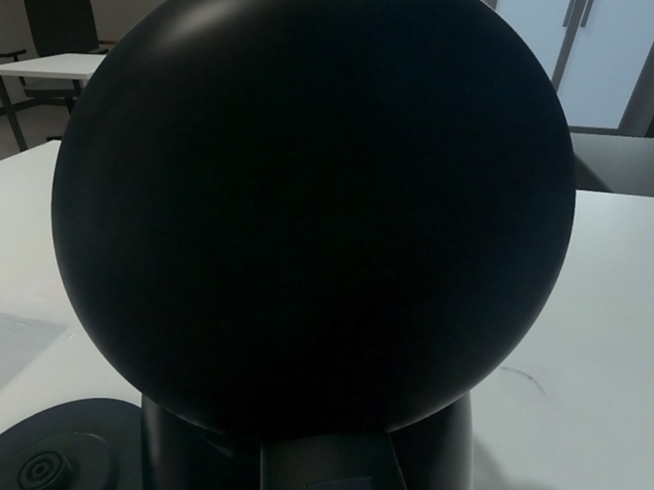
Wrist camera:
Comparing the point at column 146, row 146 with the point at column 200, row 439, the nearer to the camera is the point at column 146, row 146.
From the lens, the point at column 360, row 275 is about 8 centimetres away.
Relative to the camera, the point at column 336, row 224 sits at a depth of 7 centimetres.
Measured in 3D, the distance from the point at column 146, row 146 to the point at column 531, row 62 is 7 centimetres.
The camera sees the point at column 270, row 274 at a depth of 8 centimetres.
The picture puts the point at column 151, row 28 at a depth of 7 centimetres.
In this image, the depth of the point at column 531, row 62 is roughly 8 centimetres.
